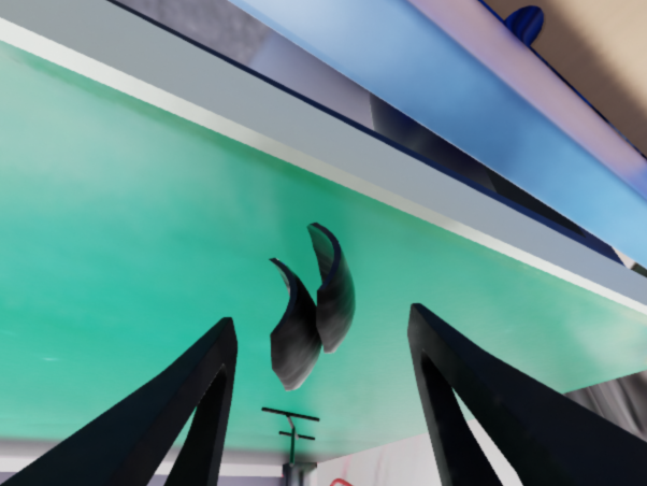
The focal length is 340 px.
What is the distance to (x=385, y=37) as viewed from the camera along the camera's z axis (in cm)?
7.1

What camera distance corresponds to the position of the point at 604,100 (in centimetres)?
23.8

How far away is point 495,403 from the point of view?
6.1cm

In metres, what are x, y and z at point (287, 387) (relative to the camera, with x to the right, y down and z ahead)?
(-0.011, 0.043, 0.102)

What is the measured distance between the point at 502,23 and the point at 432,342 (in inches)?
8.13

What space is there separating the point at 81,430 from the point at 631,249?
0.18m

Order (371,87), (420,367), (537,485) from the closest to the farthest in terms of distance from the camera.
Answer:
(537,485)
(371,87)
(420,367)

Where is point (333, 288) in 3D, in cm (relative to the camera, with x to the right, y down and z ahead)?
(0.3, 1.2, 9.2)

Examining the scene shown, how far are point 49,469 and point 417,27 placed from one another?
0.10 meters

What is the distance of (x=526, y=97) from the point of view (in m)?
0.09

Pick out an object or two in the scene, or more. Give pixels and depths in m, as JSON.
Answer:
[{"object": "black branching rods", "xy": [292, 434], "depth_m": 0.338}]

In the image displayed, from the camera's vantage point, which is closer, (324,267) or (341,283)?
(341,283)

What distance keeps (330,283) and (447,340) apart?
32mm

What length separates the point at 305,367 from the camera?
0.342 feet

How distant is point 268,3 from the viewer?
0.07 m

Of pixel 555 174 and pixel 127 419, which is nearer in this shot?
pixel 127 419

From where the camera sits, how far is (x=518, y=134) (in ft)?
0.30

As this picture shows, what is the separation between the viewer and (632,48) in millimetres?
212
